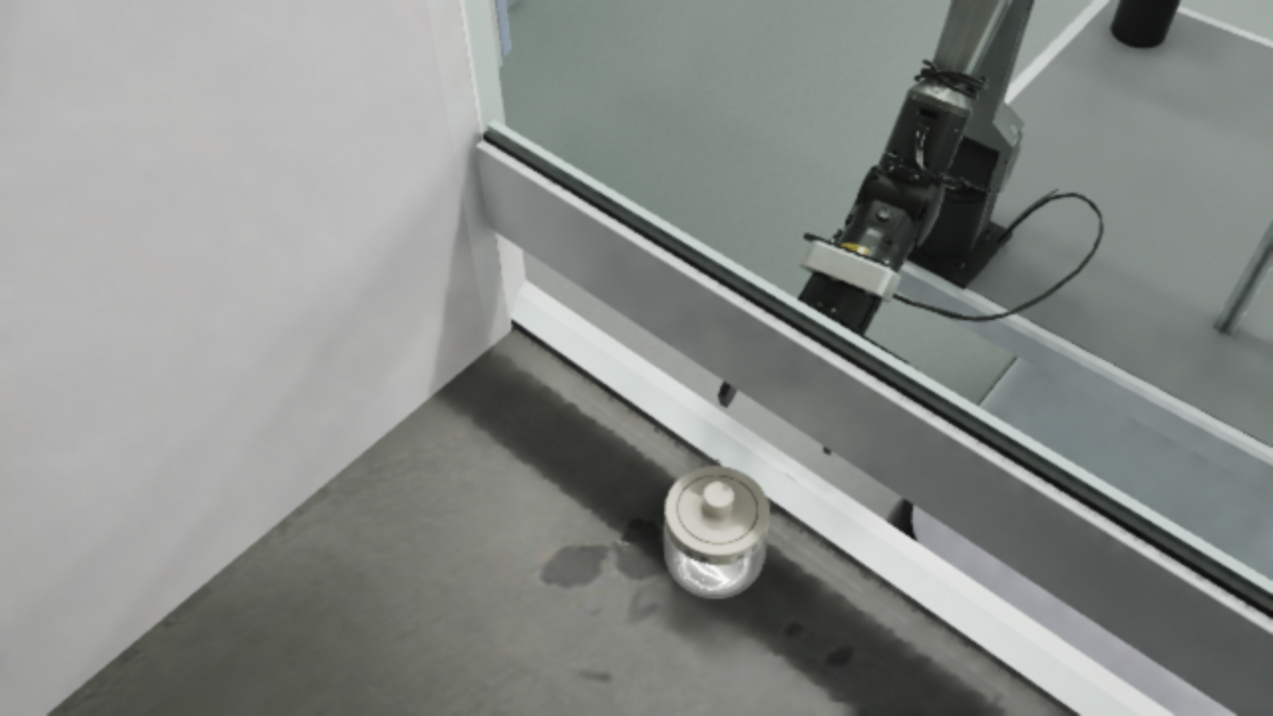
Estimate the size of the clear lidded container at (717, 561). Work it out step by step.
Physical size ≈ 10.3 cm
Edge pixels: (717, 465), (717, 598)
Apparent size = 598 - 465 = 133 px
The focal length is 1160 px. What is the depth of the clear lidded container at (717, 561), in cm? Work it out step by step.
Depth = focal length × physical size / apparent size = 1160 × 10.3 / 133 = 89.8 cm
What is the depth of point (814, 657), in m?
0.89
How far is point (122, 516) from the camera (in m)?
0.82
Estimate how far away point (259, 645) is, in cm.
90.0
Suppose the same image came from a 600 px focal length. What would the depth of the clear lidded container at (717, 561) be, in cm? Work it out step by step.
Depth = focal length × physical size / apparent size = 600 × 10.3 / 133 = 46.5 cm
